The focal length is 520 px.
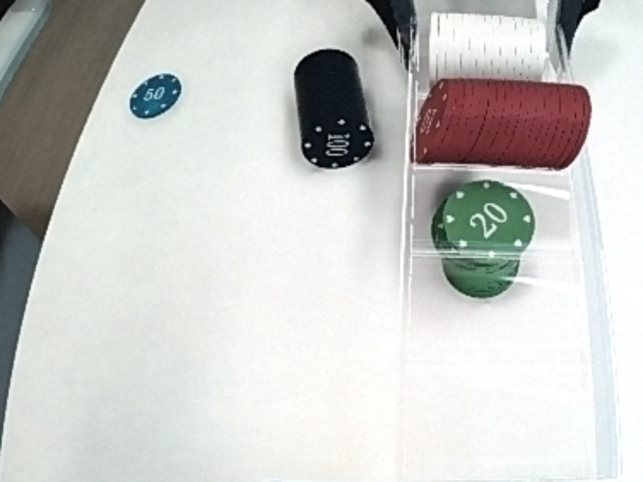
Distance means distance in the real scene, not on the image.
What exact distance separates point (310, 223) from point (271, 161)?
0.162 ft

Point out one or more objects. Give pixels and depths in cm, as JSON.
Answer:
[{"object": "clear plastic tray", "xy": [520, 409], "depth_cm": 16.7}, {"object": "blue chip", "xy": [159, 98], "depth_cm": 33.8}]

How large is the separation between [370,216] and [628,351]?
150 millimetres

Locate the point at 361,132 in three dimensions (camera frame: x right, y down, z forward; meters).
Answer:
(0.020, -0.057, 0.269)

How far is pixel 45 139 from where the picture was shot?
144.6cm

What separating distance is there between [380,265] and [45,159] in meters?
1.456

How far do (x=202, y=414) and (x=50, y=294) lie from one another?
0.423 feet

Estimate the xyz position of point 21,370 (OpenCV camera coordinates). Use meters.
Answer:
(-0.182, 0.070, 0.271)

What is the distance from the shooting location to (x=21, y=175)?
1401 mm

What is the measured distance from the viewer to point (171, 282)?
27.6 cm

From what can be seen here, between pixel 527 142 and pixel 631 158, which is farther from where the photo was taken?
pixel 631 158

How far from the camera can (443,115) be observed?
190mm

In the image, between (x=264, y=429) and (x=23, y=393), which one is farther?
(x=23, y=393)

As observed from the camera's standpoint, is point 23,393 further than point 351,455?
Yes

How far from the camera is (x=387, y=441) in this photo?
221 millimetres

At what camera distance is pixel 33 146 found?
144.6 centimetres

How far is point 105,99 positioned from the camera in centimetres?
35.5

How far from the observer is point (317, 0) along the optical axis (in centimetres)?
36.4
